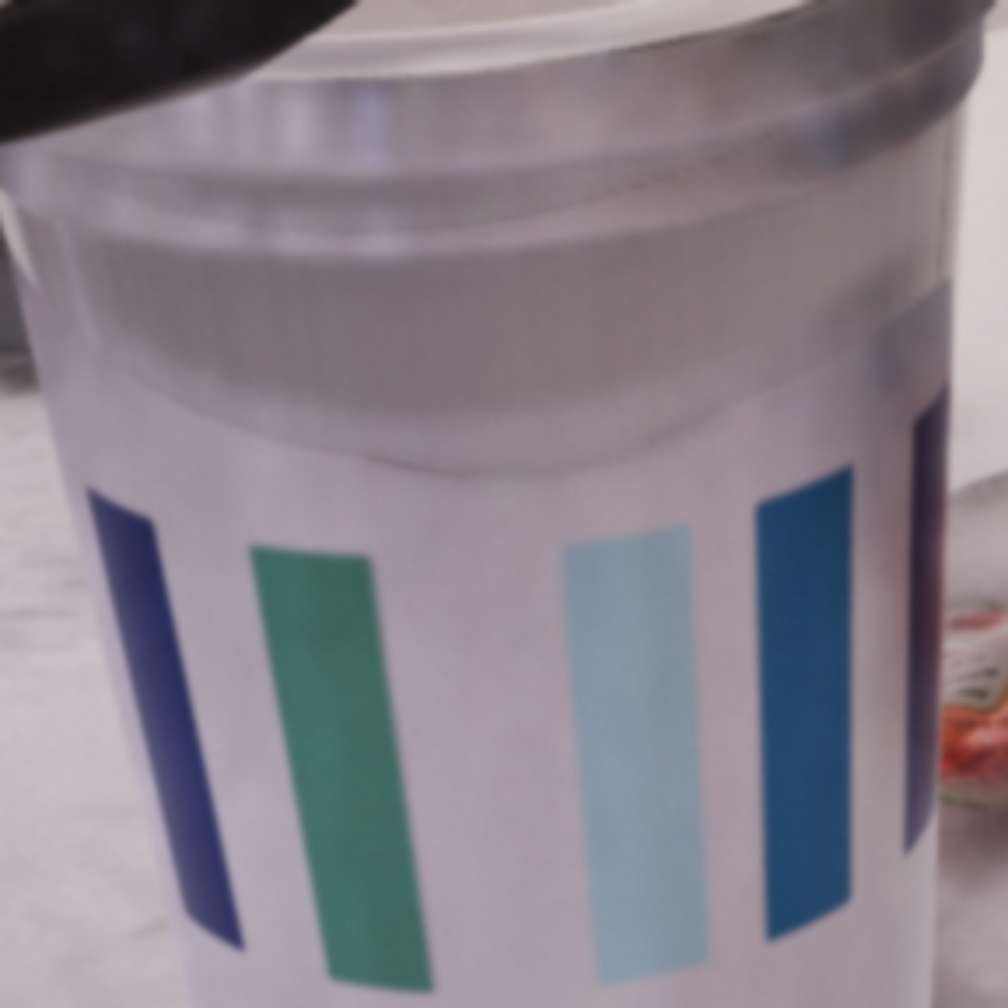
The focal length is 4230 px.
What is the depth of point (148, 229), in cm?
32.7
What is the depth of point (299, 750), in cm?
34.8
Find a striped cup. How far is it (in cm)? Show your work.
Pixel: (719, 673)
Edges: (98, 624), (944, 652)
Span in the image = sqrt((944 - 98)^2 + (652 - 624)^2) = 846 px
True span: about 7.2 cm
Depth = focal length * true span / span in the image = 4230 * 7.2 / 846 = 36.0 cm
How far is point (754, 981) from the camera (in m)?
0.36
